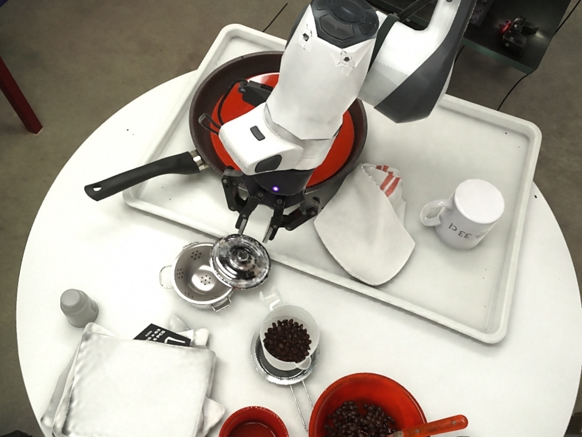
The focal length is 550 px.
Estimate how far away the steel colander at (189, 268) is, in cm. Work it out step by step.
True size: about 9.2 cm
Edges: (181, 250), (204, 303)
Size in the image = sqrt((204 - 181)^2 + (303 - 250)^2) = 58 px
Distance = focal length * true size / size in the image = 550 * 9.2 / 58 = 87.2 cm
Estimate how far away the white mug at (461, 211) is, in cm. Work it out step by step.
True size: about 12.3 cm
Edges: (439, 237), (489, 182)
Size in the image = sqrt((489 - 439)^2 + (237 - 182)^2) = 74 px
Distance = focal length * true size / size in the image = 550 * 12.3 / 74 = 91.4 cm
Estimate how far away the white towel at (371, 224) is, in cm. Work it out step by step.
True size: about 17.3 cm
Edges: (341, 266), (401, 184)
Size in the image = sqrt((401 - 341)^2 + (266 - 184)^2) = 102 px
Distance = focal length * true size / size in the image = 550 * 17.3 / 102 = 93.3 cm
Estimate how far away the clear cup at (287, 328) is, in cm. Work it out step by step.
True size: about 8.2 cm
Edges: (260, 328), (318, 328)
Size in the image = 318 - 260 = 58 px
Distance = focal length * true size / size in the image = 550 * 8.2 / 58 = 77.8 cm
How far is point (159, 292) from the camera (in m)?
0.856
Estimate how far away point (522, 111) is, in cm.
202.5
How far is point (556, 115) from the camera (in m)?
2.029
